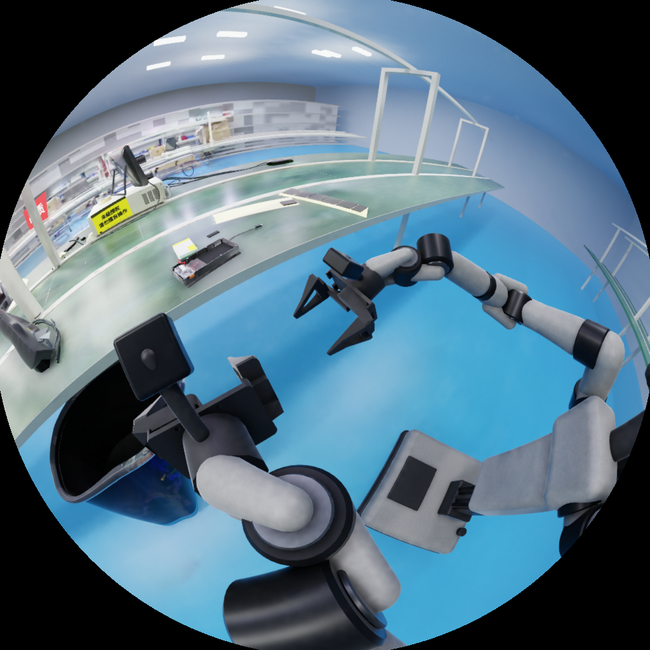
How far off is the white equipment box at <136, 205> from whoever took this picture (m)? 0.727
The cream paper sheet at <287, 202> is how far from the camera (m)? 0.761
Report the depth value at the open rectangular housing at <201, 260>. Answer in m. 0.501
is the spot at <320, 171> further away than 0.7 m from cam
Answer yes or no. yes
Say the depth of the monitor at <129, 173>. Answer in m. 0.654
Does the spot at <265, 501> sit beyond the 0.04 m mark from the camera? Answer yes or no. yes
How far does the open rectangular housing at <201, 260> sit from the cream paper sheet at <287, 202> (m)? 0.428
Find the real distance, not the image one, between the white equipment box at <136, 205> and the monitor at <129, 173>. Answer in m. 0.201
